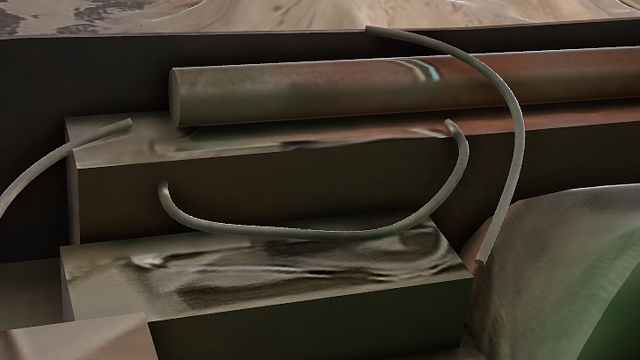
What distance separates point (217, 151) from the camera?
Depth: 16.9in.

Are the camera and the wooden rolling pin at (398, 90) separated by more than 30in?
No.

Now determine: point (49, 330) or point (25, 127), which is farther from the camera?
Point (25, 127).

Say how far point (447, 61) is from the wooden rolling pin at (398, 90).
It's about 1.2in.

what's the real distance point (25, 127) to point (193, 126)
Roughly 2.8in.

